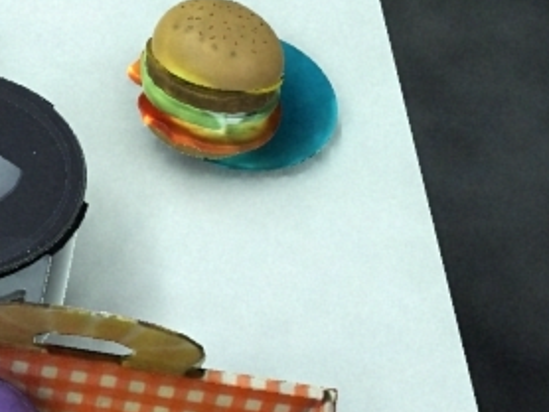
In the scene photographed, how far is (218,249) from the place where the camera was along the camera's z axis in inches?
26.39

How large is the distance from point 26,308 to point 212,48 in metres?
0.229

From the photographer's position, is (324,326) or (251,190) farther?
(251,190)

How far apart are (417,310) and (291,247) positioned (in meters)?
0.068

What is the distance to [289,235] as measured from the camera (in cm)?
68.4

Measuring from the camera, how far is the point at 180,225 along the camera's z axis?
67.5 cm

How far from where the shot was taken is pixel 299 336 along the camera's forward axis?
0.647 m

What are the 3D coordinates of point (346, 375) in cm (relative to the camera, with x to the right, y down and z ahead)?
(3.3, 7.7, 63.8)

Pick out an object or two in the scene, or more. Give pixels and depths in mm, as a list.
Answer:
- toy burger (214, 81): 660 mm
- dark saucepan lid (2, 172): 549 mm

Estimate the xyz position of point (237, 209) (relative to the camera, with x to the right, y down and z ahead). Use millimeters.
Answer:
(-18, 2, 689)

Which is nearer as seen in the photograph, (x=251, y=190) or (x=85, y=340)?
(x=85, y=340)

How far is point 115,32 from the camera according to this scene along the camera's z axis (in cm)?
75.3

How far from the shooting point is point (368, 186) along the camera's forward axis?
71.5 cm

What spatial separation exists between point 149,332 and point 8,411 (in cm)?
5.5

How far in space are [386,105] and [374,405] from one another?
0.191 meters

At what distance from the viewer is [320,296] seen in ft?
2.178

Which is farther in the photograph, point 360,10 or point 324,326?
point 360,10

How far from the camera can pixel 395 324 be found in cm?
66.2
